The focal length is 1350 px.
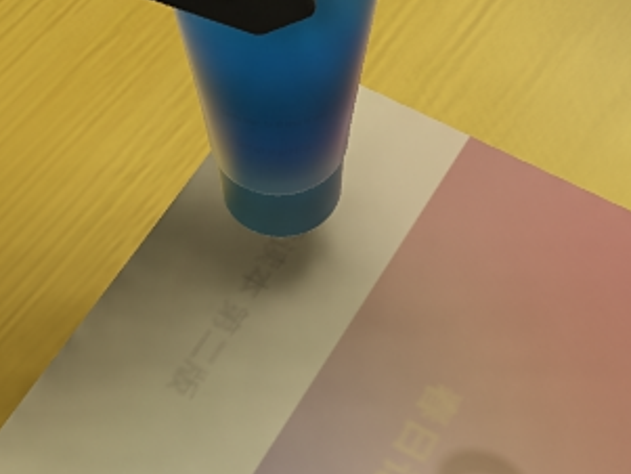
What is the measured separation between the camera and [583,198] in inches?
15.11

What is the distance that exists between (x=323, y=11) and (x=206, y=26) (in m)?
0.025

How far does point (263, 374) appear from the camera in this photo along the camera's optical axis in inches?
14.05

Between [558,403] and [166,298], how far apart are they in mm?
109

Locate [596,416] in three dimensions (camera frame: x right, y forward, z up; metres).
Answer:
(0.073, 0.349, -0.047)

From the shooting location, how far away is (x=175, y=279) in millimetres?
372

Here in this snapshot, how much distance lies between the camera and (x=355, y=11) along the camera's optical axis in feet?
0.908

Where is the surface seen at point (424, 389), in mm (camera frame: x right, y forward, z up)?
(29, 354, -40)

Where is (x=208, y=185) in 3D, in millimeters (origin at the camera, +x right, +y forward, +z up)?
(-30, 388, 15)

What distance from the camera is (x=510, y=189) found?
0.386m

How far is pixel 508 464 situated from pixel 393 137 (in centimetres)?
10.6

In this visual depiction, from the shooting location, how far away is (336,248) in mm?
376

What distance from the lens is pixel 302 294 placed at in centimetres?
36.9

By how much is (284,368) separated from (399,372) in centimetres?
3.1

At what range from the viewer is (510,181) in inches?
15.24

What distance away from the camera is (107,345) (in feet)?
1.188

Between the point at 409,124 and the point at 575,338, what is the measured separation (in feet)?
0.271

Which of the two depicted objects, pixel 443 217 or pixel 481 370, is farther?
pixel 443 217
